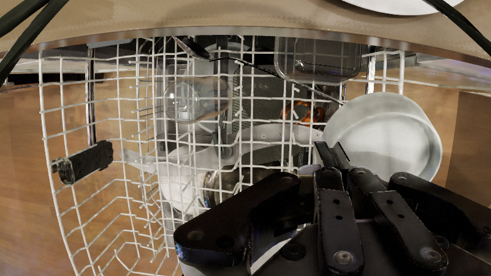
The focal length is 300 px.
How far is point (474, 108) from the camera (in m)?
1.11
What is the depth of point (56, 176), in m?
1.17
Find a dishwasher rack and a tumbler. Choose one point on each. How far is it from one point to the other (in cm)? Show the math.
Dishwasher rack: at (73, 164), depth ≈ 41.1 cm
Tumbler: at (194, 96), depth ≈ 36.6 cm
Offset in the image plane ≈ 25.1 cm
Depth offset = 41.1 - 36.6 = 4.5 cm
Straight-line distance = sqrt(offset in the image plane^2 + depth offset^2) = sqrt(25.1^2 + 4.5^2) = 25.5 cm
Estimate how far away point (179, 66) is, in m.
0.87
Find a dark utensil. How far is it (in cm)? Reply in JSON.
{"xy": [192, 46], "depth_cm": 46.0}
